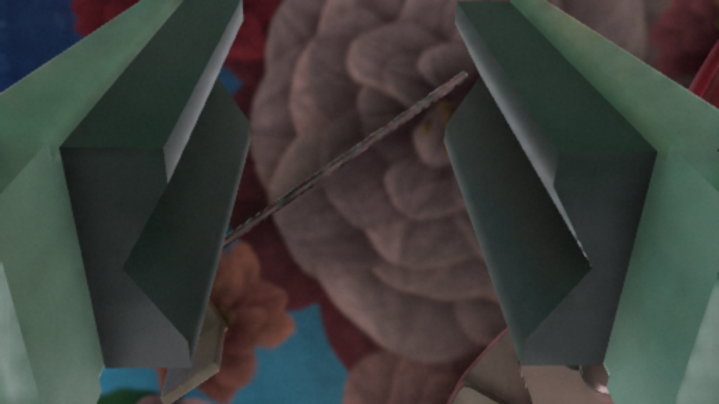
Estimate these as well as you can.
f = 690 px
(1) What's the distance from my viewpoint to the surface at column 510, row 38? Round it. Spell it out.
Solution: Three inches.
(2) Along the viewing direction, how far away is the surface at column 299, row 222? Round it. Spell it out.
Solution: Six inches.
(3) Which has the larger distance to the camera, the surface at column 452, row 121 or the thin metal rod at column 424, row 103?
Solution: The thin metal rod at column 424, row 103.
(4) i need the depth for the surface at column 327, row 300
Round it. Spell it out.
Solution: Six inches.
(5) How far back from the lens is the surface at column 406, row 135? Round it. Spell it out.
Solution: Six inches.
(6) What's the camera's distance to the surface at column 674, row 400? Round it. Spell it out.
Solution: Two inches.
